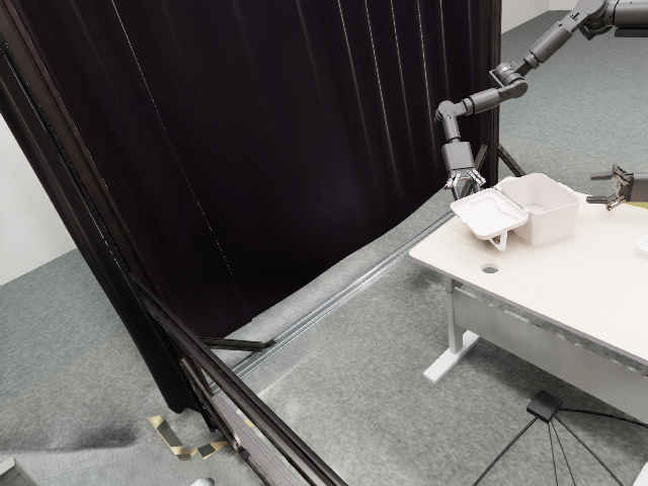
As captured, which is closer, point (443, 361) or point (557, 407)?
point (557, 407)

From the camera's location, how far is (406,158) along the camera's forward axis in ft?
8.93

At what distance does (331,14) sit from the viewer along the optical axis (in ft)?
6.86

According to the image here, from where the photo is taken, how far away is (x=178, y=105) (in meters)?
1.81

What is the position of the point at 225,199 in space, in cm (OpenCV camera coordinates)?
(-43.8, -19.1, 205.3)

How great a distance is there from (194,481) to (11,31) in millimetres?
1510

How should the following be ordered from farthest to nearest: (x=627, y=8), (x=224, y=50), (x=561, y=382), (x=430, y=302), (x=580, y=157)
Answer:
1. (x=580, y=157)
2. (x=430, y=302)
3. (x=224, y=50)
4. (x=561, y=382)
5. (x=627, y=8)

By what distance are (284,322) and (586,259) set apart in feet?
4.54

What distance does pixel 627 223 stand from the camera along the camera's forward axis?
55.61 inches

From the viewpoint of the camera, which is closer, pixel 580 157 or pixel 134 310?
pixel 134 310

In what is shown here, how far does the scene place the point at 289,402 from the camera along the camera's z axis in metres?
1.87

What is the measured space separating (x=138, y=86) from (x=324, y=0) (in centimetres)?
91.9

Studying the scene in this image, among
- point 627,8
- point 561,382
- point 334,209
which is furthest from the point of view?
point 334,209

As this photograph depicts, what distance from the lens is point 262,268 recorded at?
7.512ft

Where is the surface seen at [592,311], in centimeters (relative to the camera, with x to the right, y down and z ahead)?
(67.5, 17.2, 116.1)

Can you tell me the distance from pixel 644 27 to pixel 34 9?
1934mm

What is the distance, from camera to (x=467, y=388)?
177.0 cm

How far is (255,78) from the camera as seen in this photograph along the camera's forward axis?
6.495ft

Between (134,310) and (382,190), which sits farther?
(382,190)

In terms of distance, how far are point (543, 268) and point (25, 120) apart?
146.4cm

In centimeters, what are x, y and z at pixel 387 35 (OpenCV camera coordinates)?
(32.4, -106.1, 237.0)

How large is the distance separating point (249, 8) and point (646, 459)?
214.7 cm

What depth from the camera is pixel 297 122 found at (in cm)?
219.9
